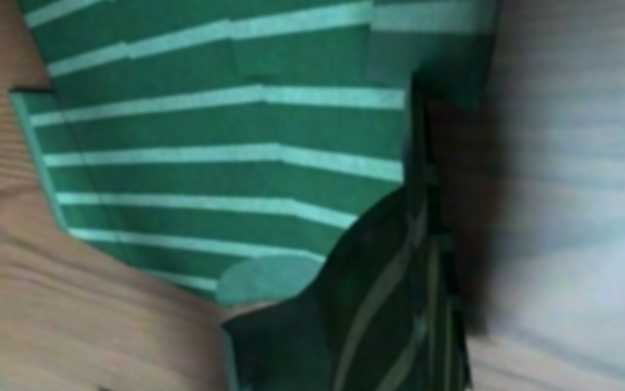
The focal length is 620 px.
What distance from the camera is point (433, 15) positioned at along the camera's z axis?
0.491ft

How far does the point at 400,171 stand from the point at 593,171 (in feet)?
0.191

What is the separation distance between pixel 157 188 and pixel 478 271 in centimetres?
17.2

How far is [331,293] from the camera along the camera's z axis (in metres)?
0.091

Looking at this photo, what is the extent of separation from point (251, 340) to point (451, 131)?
0.162 m

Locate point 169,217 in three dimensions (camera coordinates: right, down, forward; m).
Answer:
(-0.079, 0.013, 0.332)

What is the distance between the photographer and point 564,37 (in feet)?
0.638

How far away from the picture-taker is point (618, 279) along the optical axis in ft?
0.709

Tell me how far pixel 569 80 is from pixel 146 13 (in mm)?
172

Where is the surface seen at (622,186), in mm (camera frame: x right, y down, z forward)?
(93, -1, 203)

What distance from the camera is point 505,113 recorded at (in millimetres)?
213

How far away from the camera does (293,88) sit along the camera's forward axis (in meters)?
0.242

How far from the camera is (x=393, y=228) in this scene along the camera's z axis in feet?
0.393

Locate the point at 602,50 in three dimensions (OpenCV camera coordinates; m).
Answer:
(0.080, -0.039, 0.190)

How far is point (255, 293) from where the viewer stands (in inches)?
12.63

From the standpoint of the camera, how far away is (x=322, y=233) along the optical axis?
0.270 m
